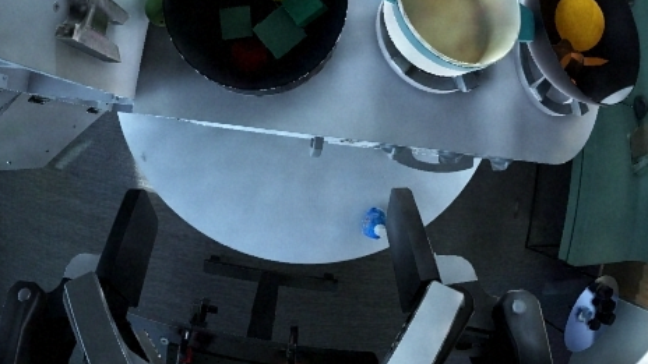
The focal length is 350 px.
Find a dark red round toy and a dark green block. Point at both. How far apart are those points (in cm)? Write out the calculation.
Dark red round toy: at (253, 52), depth ≈ 34.8 cm
Dark green block: at (275, 38), depth ≈ 34.0 cm
Offset across the image ≈ 2.6 cm
Depth offset = 34.8 − 34.0 = 0.8 cm
Straight-line distance = √(offset across the image² + depth offset²) = √(2.6² + 0.8²) = 2.7 cm
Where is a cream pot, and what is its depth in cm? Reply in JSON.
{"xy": [443, 0], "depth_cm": 31.6}
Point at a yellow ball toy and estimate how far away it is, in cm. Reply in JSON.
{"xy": [584, 27], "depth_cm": 26.5}
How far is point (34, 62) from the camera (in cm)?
18.0
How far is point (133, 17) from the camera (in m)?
0.309
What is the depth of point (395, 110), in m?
0.339
